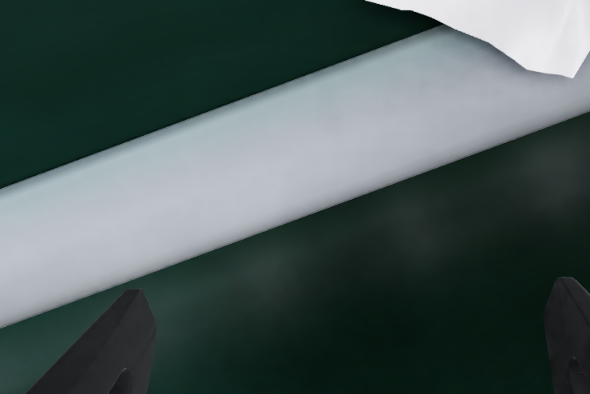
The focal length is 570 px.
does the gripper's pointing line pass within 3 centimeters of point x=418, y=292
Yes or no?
no

